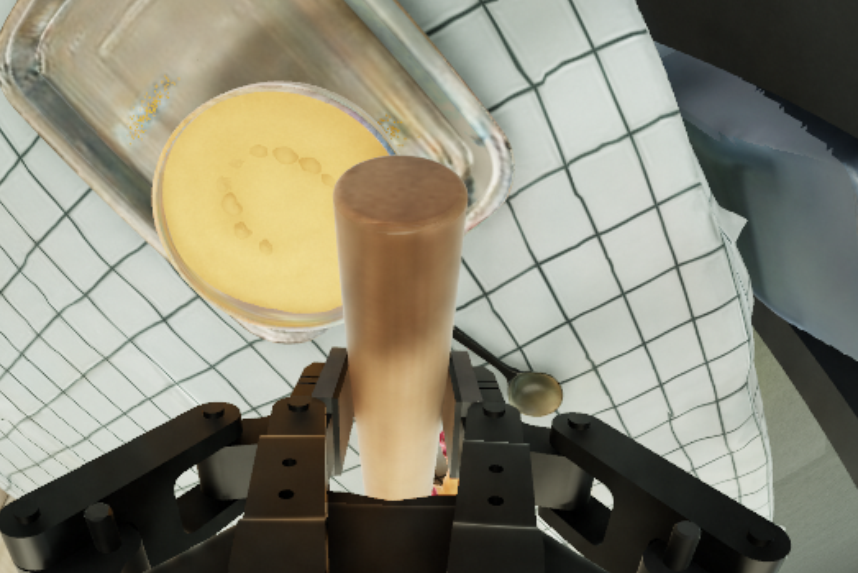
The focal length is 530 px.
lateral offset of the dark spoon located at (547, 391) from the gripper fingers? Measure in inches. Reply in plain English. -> The lateral move that lines the hand up with the dark spoon located at (547, 391) is 3.7 inches to the right.
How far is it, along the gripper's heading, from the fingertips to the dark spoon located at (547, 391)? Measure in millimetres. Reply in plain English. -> Looking down the gripper's axis, the fingertips are behind the dark spoon located at (547, 391) by 173 millimetres.
